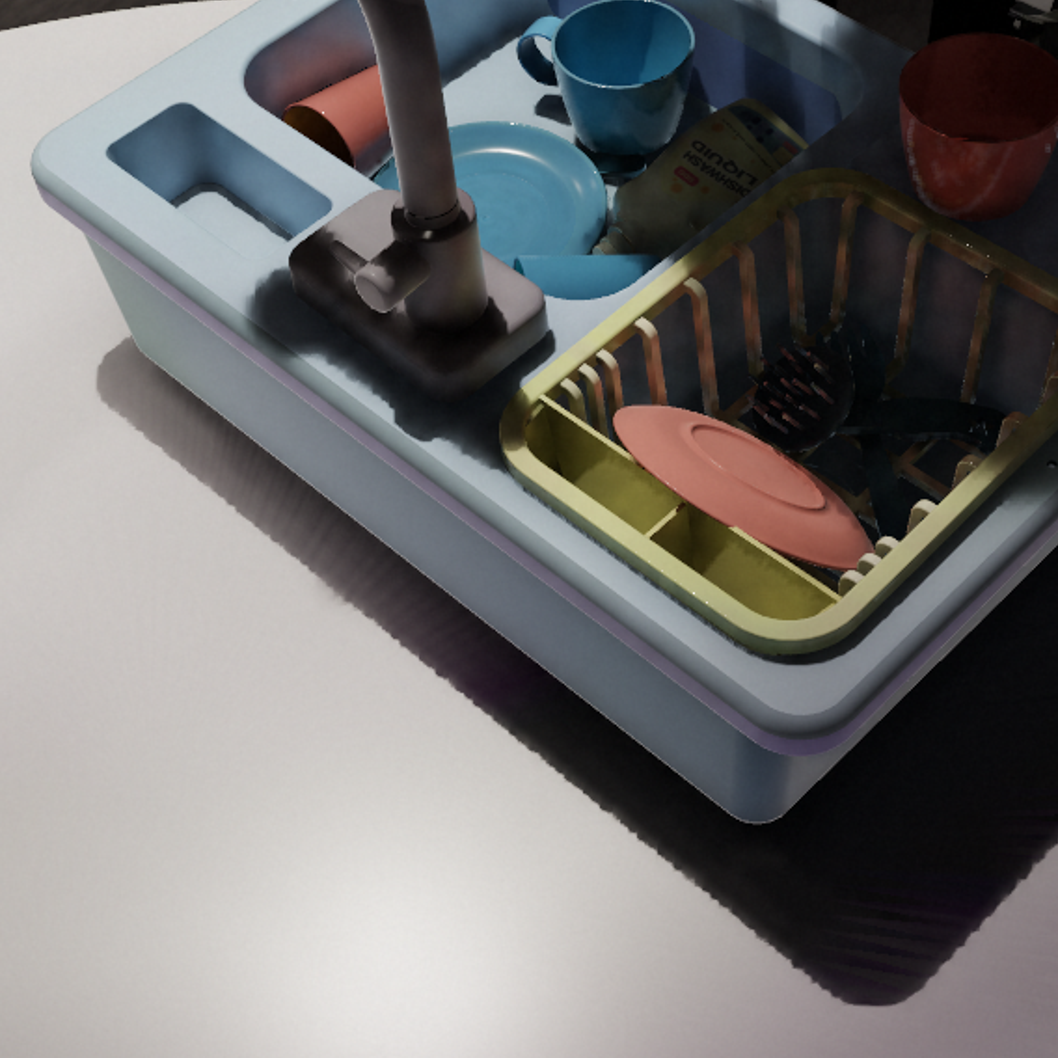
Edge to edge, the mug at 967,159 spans 6.1cm.
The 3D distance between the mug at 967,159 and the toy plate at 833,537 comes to 13.9cm.
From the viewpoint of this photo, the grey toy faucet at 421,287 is 61.2cm away.
